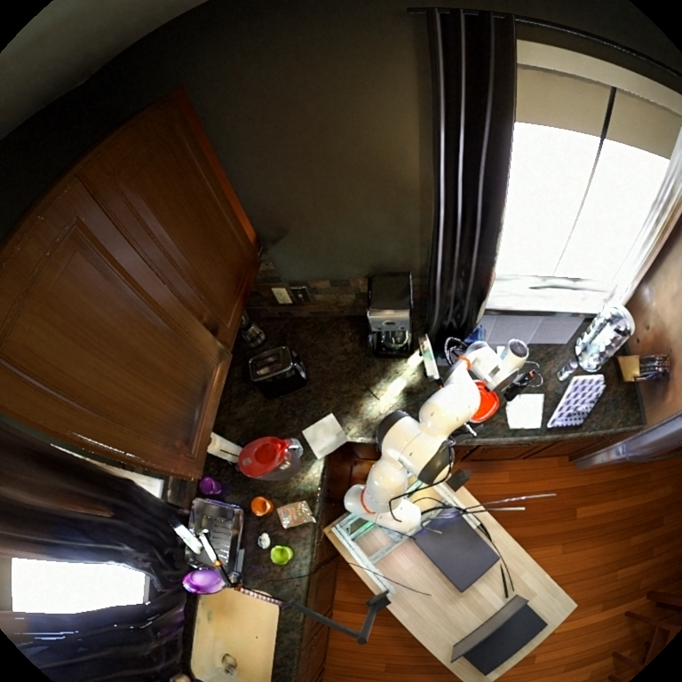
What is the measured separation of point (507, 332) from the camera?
1.387 metres

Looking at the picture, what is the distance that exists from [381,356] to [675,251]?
1.533m

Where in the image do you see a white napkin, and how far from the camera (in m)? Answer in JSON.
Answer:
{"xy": [521, 413], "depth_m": 1.176}

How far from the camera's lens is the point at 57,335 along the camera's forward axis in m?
0.392

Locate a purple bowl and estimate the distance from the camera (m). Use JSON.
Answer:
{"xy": [201, 577], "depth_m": 0.870}

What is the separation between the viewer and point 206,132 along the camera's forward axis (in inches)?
30.72

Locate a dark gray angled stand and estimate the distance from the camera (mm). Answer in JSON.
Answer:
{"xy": [503, 629], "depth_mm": 763}

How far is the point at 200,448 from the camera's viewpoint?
81.0 cm

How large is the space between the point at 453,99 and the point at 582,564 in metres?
2.730

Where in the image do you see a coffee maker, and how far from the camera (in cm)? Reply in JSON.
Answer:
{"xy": [380, 305], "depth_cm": 118.7}

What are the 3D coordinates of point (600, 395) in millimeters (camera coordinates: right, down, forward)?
(1264, 266, 1105)

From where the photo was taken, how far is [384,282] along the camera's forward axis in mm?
1224

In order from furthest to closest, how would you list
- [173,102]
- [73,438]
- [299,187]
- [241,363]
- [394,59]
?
[241,363]
[299,187]
[173,102]
[394,59]
[73,438]

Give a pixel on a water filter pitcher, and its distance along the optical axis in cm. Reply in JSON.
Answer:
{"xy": [294, 461], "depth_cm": 115.0}

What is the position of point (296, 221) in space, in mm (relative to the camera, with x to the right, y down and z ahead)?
(-172, -459, 1114)

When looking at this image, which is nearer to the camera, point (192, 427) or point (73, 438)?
point (73, 438)

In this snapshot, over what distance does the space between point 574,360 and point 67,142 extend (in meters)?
2.126

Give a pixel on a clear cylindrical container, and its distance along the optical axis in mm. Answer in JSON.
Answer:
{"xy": [602, 343], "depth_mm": 1036}

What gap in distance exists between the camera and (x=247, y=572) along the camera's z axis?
1045mm

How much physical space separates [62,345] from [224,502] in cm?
111.5

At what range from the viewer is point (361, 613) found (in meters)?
1.510

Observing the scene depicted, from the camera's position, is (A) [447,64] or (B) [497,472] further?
(B) [497,472]

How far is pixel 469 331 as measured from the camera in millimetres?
1379
